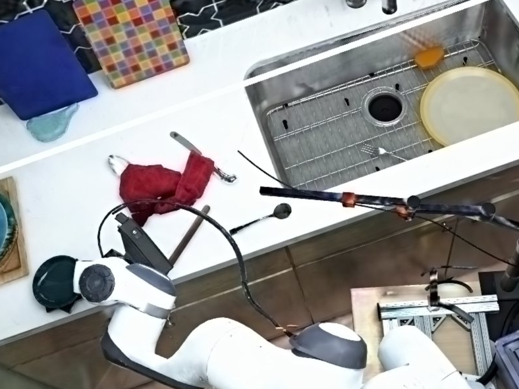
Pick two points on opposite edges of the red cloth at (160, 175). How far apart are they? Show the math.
True size ~ 23.5 cm
Edge pixels: (121, 174), (210, 178)
Size in pixels = sqrt((210 - 121)**2 + (178 - 174)**2) = 89 px
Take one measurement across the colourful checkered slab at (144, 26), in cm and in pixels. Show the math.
True size ~ 22.7 cm
Edge pixels: (92, 46), (174, 16)
Size in pixels = sqrt((174 - 92)**2 + (46 - 16)**2) = 87 px
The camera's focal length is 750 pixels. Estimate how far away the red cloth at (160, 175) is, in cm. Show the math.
Depth = focal length * true size / size in pixels = 750 * 23.5 / 89 = 198.0 cm
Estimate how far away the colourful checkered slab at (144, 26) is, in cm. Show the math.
Depth = focal length * true size / size in pixels = 750 * 22.7 / 87 = 195.7 cm
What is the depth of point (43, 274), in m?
1.811
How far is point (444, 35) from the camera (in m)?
2.130
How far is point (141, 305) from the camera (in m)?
1.363
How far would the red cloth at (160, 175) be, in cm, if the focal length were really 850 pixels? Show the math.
Depth = focal length * true size / size in pixels = 850 * 23.5 / 89 = 224.4 cm
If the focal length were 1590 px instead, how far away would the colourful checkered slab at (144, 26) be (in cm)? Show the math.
Depth = focal length * true size / size in pixels = 1590 * 22.7 / 87 = 414.9 cm
